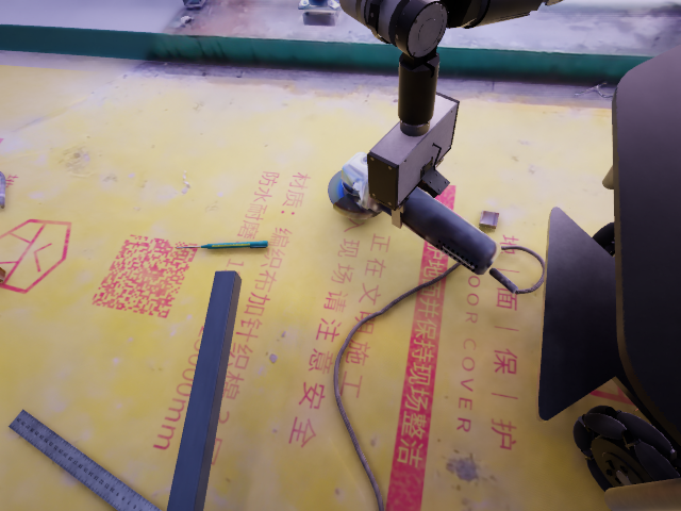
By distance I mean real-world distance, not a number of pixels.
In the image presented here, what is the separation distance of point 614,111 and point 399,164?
0.216 m

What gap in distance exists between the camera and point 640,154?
35.7 cm

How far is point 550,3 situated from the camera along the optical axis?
629 millimetres

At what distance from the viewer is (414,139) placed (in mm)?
529

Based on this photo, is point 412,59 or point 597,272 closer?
point 412,59

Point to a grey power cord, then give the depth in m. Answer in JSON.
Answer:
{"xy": [368, 472], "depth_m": 0.537}

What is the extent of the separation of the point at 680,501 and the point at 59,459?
0.684m

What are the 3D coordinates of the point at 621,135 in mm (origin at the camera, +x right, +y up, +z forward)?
(241, 102, 369)

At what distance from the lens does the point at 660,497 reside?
0.312 metres

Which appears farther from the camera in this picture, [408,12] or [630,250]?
[408,12]

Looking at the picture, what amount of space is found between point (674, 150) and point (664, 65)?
113 mm

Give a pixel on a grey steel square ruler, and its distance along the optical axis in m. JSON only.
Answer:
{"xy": [33, 430], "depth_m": 0.607}

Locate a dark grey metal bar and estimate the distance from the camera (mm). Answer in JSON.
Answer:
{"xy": [197, 450], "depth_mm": 475}

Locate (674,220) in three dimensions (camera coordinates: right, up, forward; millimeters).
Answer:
(248, 26, 321)

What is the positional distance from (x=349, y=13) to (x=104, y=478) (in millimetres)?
649

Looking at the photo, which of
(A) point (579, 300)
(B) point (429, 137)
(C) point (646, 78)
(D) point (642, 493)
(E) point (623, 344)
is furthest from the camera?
(B) point (429, 137)

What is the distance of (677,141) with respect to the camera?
0.361 metres

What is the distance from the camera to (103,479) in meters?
0.563

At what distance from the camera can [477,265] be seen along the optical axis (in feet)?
2.047

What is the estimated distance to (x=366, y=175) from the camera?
0.667m
